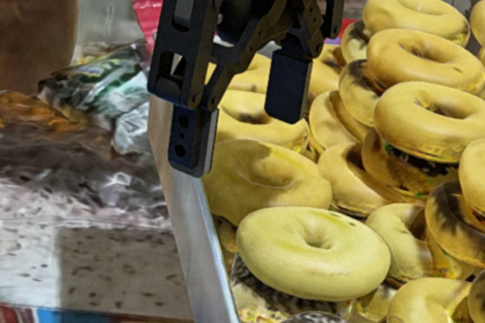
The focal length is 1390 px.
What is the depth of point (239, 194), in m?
0.779
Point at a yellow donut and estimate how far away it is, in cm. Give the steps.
Position in the image: (335, 265)
Opposite edges: (236, 243), (390, 264)
Span in the image = √((390 - 236)² + (264 - 243)²) = 155 px
Physical span ≈ 8.2 cm
Depth = focal length · physical span / span in the image = 1390 · 8.2 / 155 = 73.5 cm
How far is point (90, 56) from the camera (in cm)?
142.9
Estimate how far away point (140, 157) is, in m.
1.233
